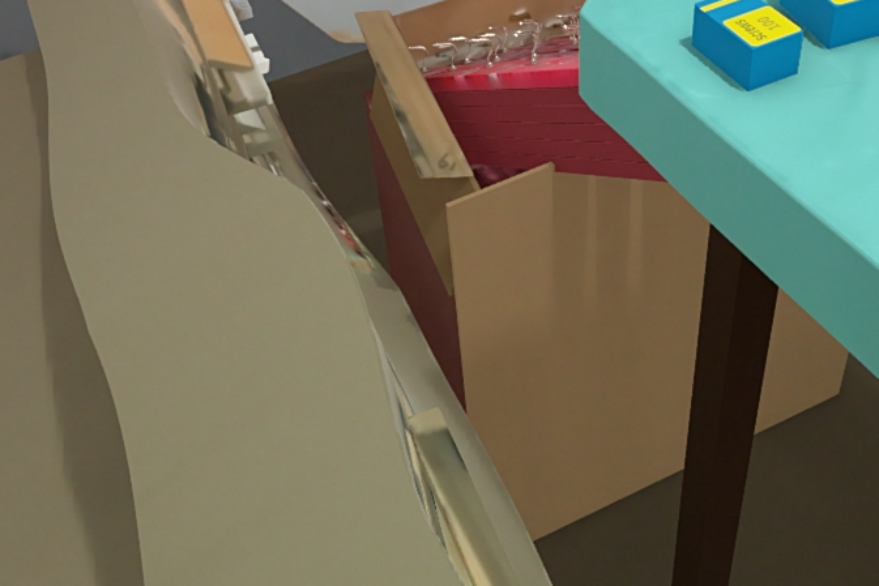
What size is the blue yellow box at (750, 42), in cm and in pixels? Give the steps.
Real size ≈ 7.3 cm
Edges: (697, 2), (793, 75)
Apparent size = √((793 − 697)² + (75 − 2)²) = 121 px
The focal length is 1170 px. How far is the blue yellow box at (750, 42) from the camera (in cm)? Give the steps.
Depth = focal length × real size / apparent size = 1170 × 7.3 / 121 = 70.6 cm
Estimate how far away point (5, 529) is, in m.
1.124
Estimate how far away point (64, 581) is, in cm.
107.4
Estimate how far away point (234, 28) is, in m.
1.338
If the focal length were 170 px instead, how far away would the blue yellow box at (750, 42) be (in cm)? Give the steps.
Depth = focal length × real size / apparent size = 170 × 7.3 / 121 = 10.3 cm
